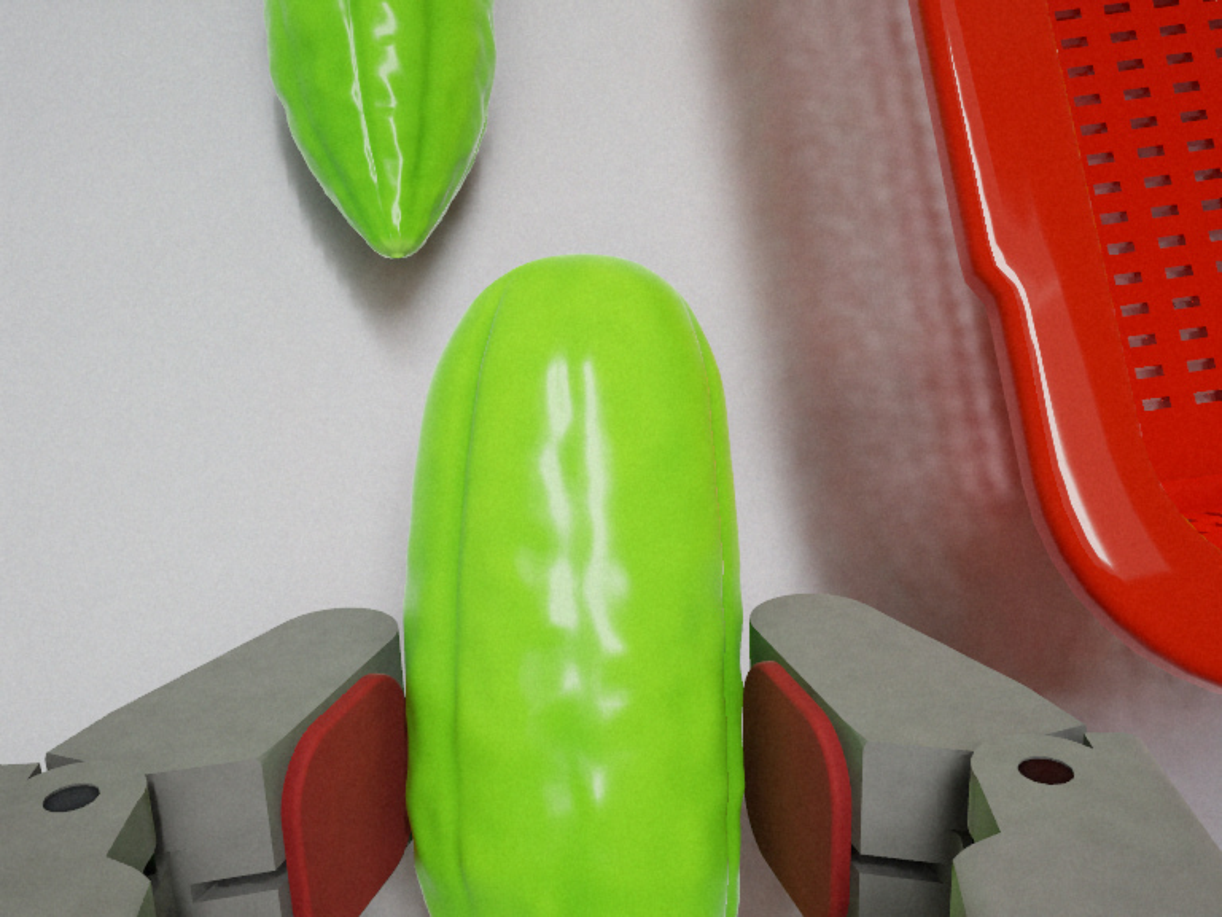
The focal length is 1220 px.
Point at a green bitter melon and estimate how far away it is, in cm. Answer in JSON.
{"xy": [635, 602], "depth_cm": 16.1}
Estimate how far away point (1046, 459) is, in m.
0.16
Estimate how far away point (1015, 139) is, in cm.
17.2
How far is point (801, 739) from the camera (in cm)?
15.8
